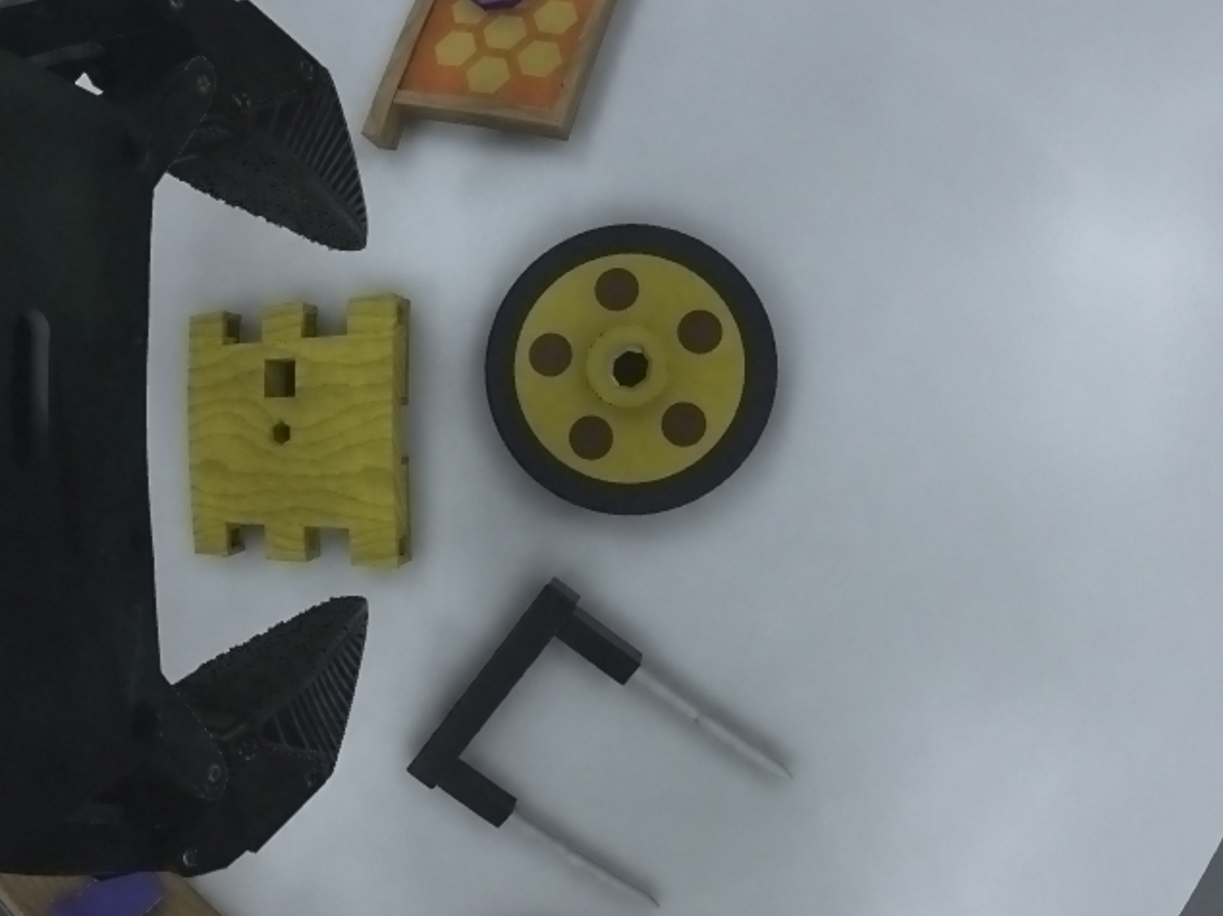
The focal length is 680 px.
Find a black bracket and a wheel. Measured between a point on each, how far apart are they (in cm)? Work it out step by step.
Black bracket: at (444, 751), depth ≈ 19.6 cm
Wheel: at (554, 373), depth ≈ 18.0 cm
Offset across the image ≈ 12.0 cm
Depth offset = 19.6 - 18.0 = 1.6 cm
Straight-line distance = √(offset across the image² + depth offset²) = √(12.0² + 1.6²) = 12.1 cm
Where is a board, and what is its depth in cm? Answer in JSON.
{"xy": [253, 454], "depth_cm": 18.8}
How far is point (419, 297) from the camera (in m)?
0.193
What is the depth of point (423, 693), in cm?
20.6
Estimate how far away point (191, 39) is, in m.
0.074
